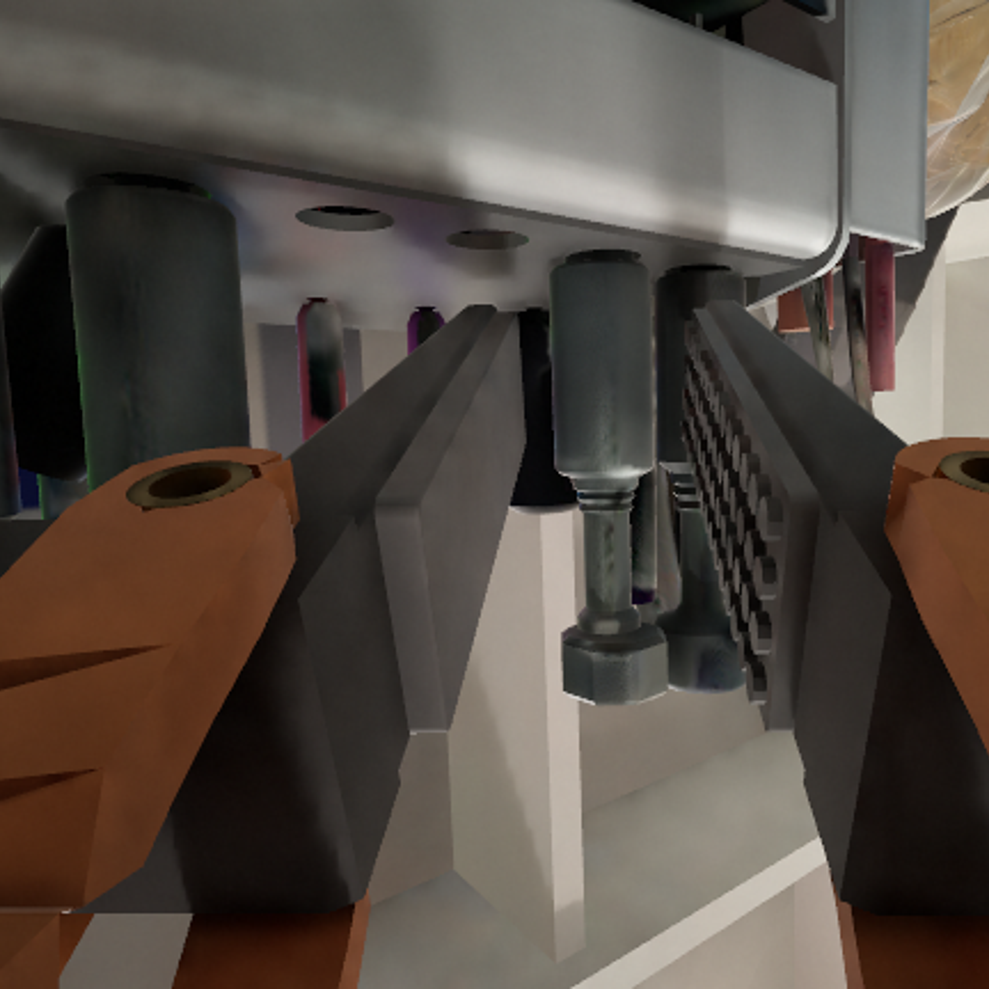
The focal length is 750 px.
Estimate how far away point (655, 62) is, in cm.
9.6
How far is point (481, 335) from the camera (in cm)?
9.3
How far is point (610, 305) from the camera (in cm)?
10.9
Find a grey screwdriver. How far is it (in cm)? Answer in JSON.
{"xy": [616, 310], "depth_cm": 10.9}
